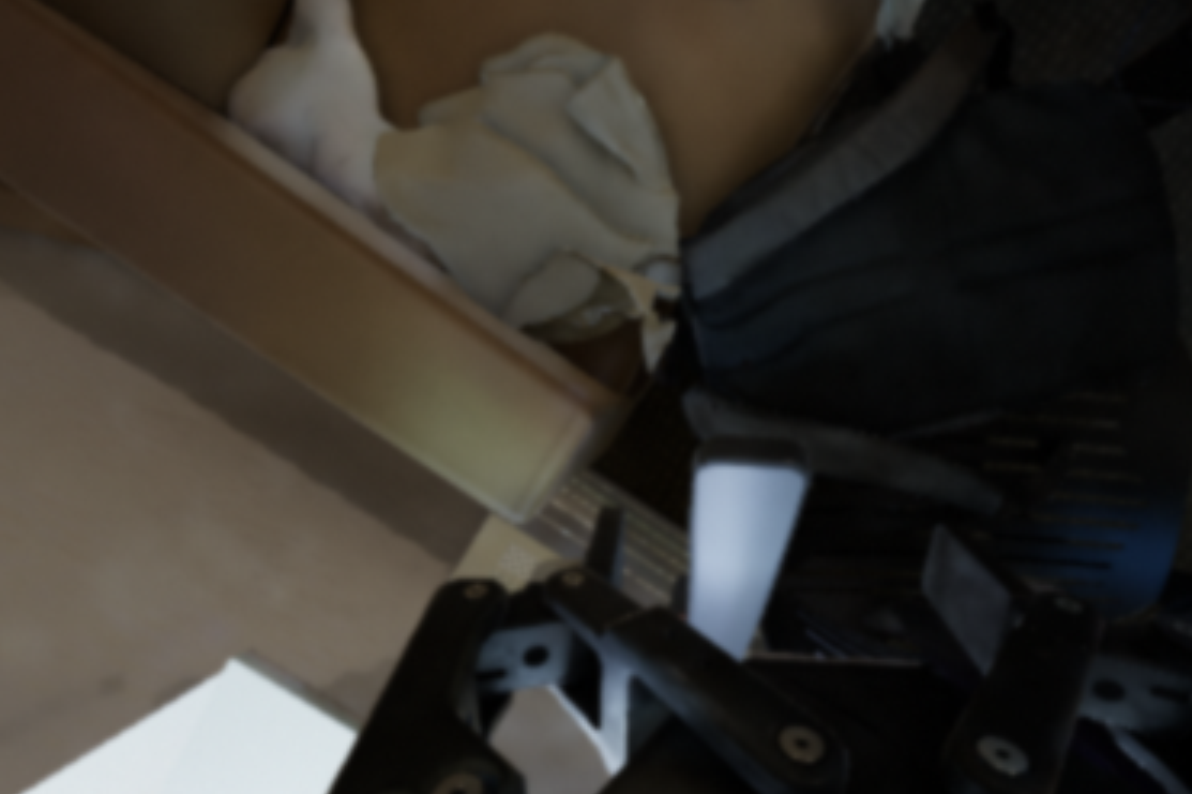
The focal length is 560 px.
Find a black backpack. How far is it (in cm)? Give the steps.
Position in the image: (878, 236)
Endpoints: (807, 138), (1069, 474)
Span in pixels = sqrt((1069 - 807)^2 + (474 - 138)^2) = 426 px
Physical span ≈ 42.2 cm
Depth = focal length * physical span / span in pixels = 560 * 42.2 / 426 = 55.5 cm
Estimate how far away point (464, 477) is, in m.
0.40
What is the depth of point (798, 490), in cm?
25.4
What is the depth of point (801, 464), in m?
0.25
